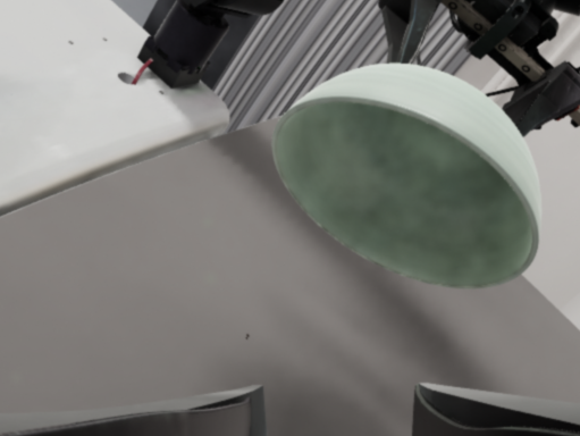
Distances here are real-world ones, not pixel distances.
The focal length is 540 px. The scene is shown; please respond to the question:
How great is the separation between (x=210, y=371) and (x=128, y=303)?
0.202 ft

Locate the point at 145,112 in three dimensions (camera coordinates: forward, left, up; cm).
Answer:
(45.5, 12.8, 9.2)

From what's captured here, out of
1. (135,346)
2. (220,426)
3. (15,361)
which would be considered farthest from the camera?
(135,346)

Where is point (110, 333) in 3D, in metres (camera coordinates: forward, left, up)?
(0.278, 0.099, -0.062)

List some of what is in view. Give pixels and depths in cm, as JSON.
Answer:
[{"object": "green bowl", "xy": [368, 166], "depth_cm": 30.1}]

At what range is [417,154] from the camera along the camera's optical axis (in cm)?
28.8

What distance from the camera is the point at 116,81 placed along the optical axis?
46.3 centimetres

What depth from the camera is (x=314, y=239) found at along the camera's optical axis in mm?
469

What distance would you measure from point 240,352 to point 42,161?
0.601 feet

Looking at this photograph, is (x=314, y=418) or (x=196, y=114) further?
(x=196, y=114)

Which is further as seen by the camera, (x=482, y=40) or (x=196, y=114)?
(x=196, y=114)

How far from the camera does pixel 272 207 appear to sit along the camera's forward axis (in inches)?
18.43

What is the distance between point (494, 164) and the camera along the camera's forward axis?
7.25 inches

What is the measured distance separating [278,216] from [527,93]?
23.8cm

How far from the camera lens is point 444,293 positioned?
1.753 feet

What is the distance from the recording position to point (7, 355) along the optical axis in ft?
0.76

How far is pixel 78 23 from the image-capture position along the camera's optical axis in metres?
0.50
